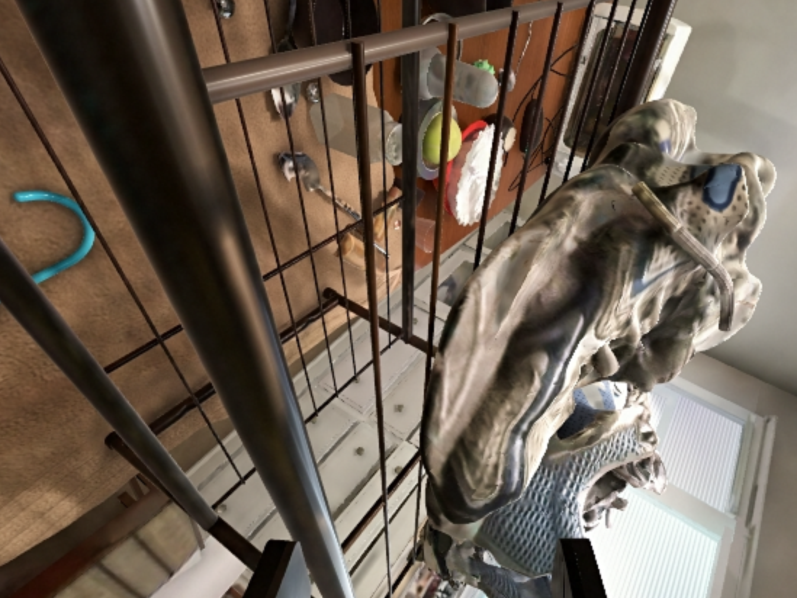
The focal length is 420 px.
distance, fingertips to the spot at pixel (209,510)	13.0 inches.
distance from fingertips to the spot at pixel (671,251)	5.0 inches.
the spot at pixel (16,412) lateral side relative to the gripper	Left.
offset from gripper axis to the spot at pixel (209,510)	8.0 inches to the left and 7.8 inches down.
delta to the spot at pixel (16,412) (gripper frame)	13.1 inches to the left, 4.3 inches down and 7.3 inches forward.
